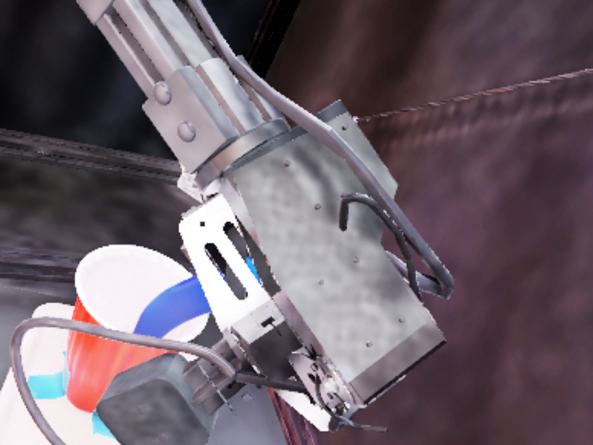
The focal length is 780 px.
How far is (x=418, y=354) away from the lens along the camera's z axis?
12.59 inches

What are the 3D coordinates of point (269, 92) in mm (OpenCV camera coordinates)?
(-10, -51, 322)

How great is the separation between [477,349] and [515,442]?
0.230 feet

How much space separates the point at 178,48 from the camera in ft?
1.10

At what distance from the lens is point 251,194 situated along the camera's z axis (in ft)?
1.05

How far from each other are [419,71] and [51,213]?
0.38m

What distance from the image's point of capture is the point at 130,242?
0.79m

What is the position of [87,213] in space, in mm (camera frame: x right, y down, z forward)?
(-203, -7, 798)

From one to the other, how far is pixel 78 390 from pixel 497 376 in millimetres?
310

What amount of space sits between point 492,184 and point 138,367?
26.7cm

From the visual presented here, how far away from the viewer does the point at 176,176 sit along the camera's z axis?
0.89 m

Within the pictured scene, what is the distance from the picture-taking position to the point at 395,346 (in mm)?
318

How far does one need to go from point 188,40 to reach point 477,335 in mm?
292

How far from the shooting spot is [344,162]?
0.33 metres

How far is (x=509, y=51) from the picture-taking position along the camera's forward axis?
53.4 cm

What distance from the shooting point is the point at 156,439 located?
1.324 ft

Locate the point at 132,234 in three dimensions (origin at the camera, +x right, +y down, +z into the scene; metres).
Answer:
(-0.162, 0.014, 0.801)
